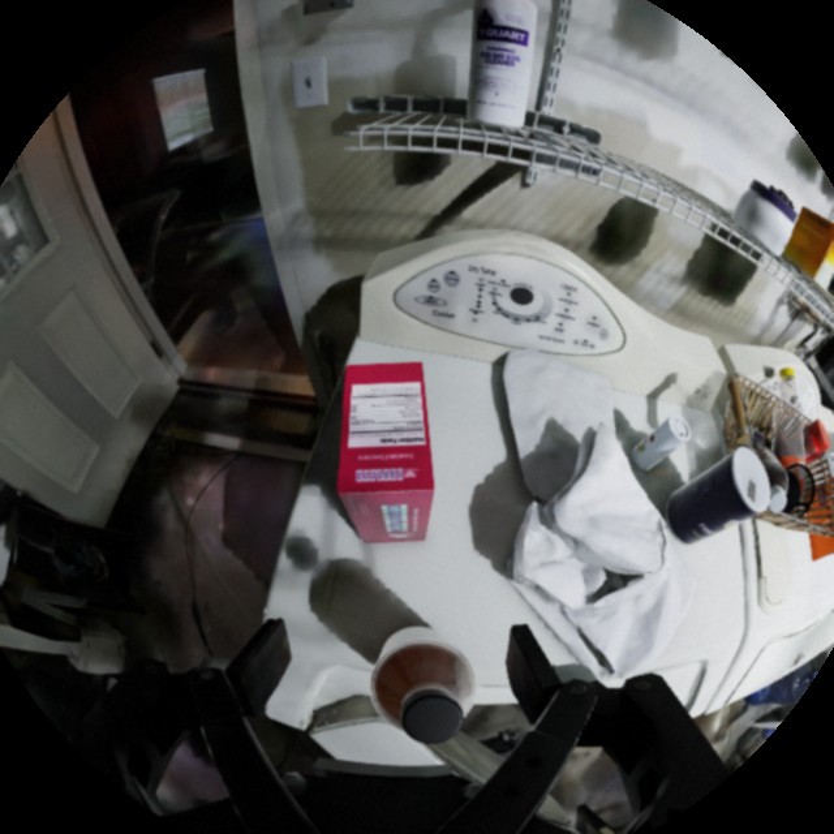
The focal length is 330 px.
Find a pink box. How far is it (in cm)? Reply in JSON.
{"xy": [394, 394], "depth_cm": 26.1}
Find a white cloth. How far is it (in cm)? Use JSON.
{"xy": [607, 579], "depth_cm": 28.8}
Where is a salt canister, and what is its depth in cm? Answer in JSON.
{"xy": [748, 485], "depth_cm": 22.8}
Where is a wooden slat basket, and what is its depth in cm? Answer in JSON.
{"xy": [733, 441], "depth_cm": 37.2}
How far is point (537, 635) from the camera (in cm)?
27.9
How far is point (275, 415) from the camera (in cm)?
127.2
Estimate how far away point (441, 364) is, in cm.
47.2
